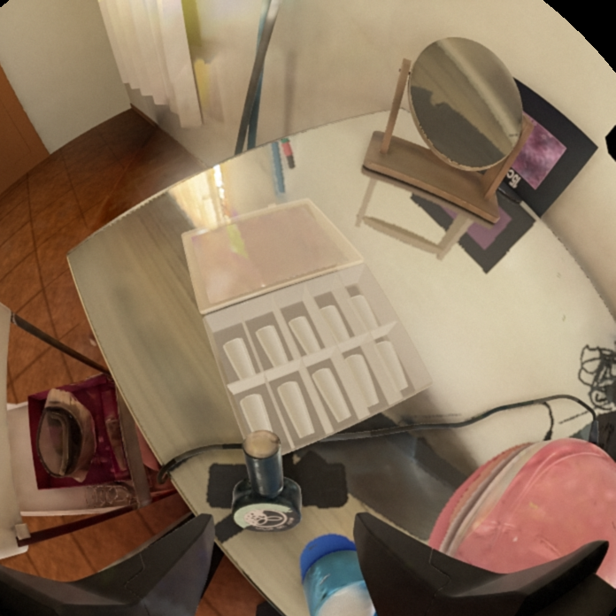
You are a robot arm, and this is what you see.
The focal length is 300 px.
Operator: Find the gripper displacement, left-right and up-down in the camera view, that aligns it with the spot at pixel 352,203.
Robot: Right: 7.9 cm, then up: 20.9 cm.
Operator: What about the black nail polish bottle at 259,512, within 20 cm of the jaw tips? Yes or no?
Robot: Yes.
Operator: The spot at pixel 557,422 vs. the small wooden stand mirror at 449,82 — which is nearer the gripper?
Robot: The spot at pixel 557,422.
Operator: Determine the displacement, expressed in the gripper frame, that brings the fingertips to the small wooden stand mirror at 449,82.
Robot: Right: 18.1 cm, then up: 33.7 cm, then forward: 10.9 cm.
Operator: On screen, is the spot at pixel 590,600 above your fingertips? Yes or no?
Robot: No.
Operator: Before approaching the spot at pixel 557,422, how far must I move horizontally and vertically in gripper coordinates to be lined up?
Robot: Right: 29.2 cm, then down: 2.3 cm.
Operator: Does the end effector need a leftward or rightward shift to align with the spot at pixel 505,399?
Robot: Right.
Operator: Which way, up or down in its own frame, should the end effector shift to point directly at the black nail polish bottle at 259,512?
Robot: Down.
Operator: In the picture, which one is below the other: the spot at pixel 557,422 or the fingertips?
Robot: The fingertips.
